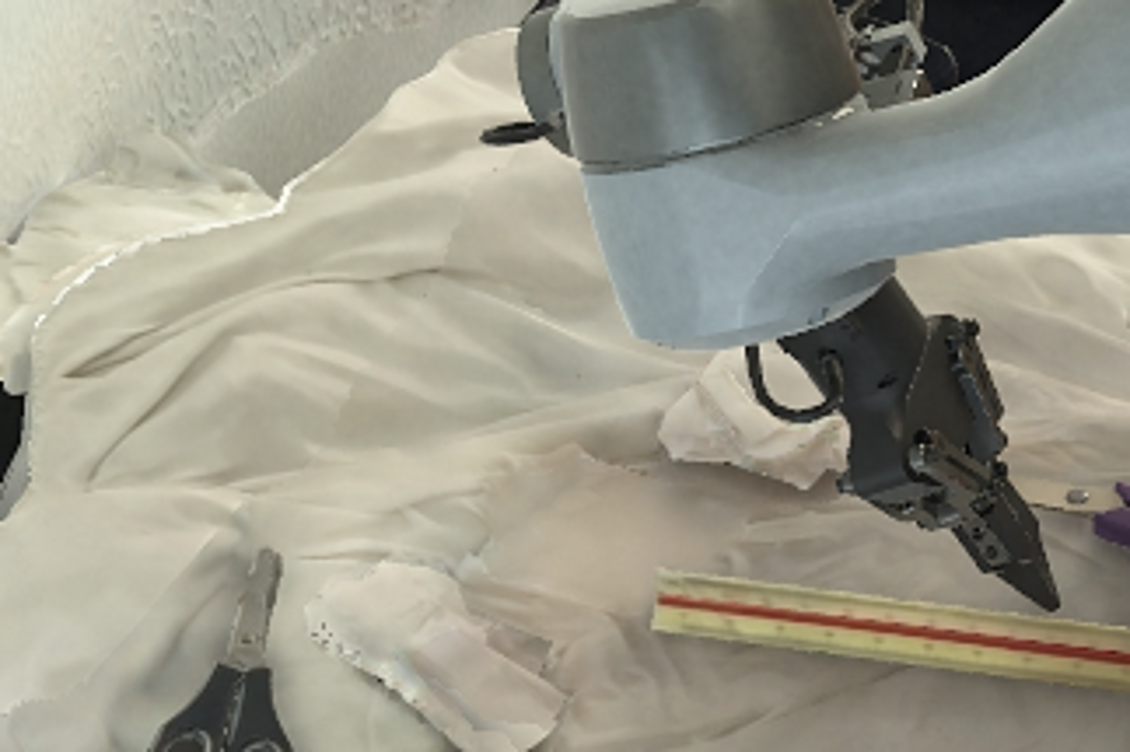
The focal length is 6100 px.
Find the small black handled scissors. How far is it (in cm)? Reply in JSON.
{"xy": [190, 722], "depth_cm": 234.9}
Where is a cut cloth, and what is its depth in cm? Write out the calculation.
Location: (512, 715)
Edges: (411, 654), (541, 741)
Size in the image = √((541 - 411)² + (741 - 654)²) = 156 px
Real size ≈ 6.3 cm
Depth = focal length × real size / size in the image = 6100 × 6.3 / 156 = 246.3 cm
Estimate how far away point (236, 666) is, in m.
2.380
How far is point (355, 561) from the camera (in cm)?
242.6
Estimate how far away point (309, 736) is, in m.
2.360
